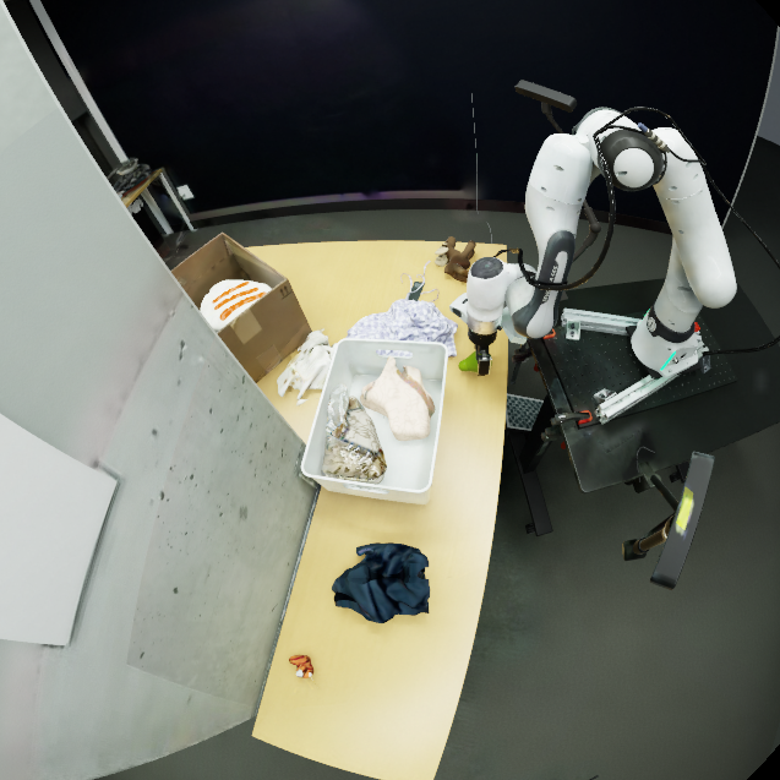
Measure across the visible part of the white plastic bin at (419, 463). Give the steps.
Actual size ≈ 39.8 cm
Opposite edges: (363, 495), (386, 339)
Size in pixels = √((386 − 363)² + (495 − 339)²) = 158 px
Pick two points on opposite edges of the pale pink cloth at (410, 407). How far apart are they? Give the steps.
Actual size ≈ 19.1 cm
Opposite edges: (380, 376), (429, 427)
Size in pixels = √((429 − 380)² + (427 − 376)²) = 71 px
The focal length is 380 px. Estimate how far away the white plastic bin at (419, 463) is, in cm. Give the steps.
Distance from the camera = focal length × actual size ÷ size in pixels = 380 × 39.8 ÷ 158 = 95.7 cm
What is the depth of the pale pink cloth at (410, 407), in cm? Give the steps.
Distance from the camera = focal length × actual size ÷ size in pixels = 380 × 19.1 ÷ 71 = 102.2 cm
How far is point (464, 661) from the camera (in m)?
0.677
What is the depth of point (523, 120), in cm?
187.7
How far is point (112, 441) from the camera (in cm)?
37.1
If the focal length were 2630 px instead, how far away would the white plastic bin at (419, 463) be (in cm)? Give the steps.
Distance from the camera = focal length × actual size ÷ size in pixels = 2630 × 39.8 ÷ 158 = 662.5 cm
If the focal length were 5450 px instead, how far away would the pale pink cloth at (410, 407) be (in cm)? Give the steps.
Distance from the camera = focal length × actual size ÷ size in pixels = 5450 × 19.1 ÷ 71 = 1466.1 cm
